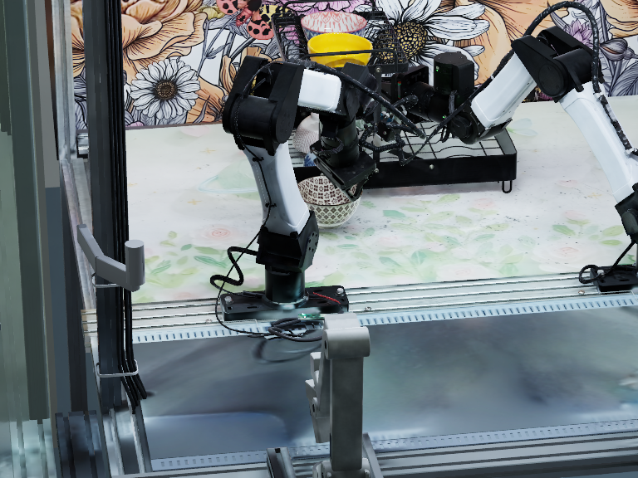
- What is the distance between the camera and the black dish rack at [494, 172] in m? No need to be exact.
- 4.1 m
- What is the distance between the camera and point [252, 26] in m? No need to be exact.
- 4.4 m
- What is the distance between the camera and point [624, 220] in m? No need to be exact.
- 3.8 m
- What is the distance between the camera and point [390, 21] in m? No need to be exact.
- 4.5 m
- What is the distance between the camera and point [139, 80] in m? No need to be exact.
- 4.4 m
